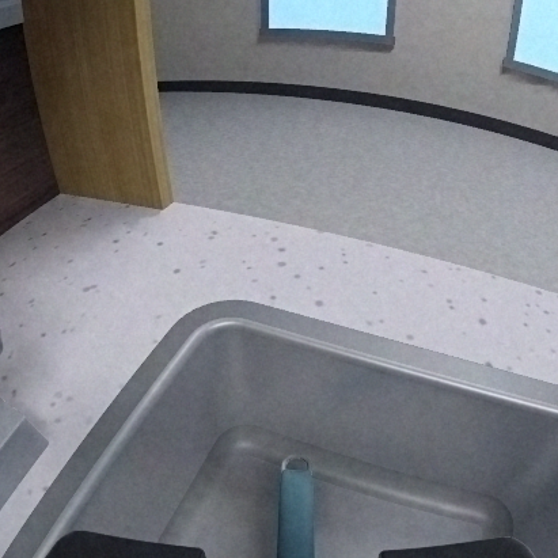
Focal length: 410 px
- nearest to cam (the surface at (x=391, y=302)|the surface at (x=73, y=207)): The surface at (x=391, y=302)
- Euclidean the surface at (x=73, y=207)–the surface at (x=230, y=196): 1354 mm
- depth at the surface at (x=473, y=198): 1586 mm
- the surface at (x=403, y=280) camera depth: 188 mm
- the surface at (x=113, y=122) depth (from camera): 221 mm
